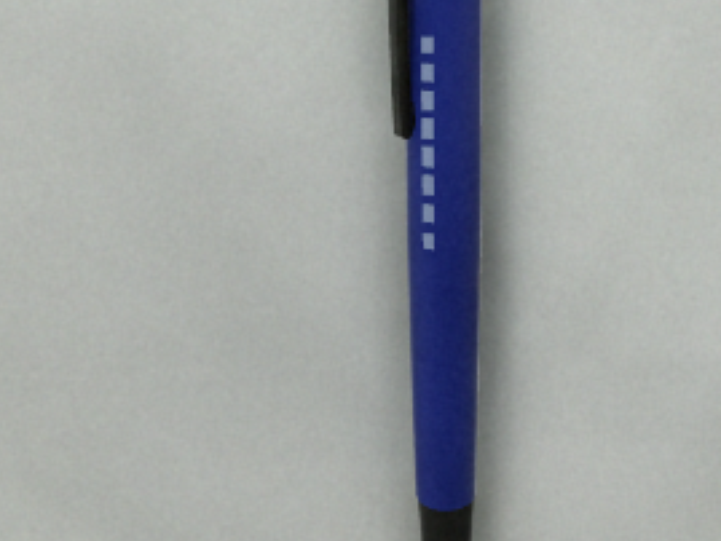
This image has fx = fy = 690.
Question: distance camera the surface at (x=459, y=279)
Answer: 3.8 inches

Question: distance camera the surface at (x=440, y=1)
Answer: 3.3 inches

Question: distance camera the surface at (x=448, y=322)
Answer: 3.9 inches

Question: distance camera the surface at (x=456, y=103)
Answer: 3.5 inches

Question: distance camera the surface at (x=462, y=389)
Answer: 4.0 inches

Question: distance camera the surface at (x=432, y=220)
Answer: 3.7 inches

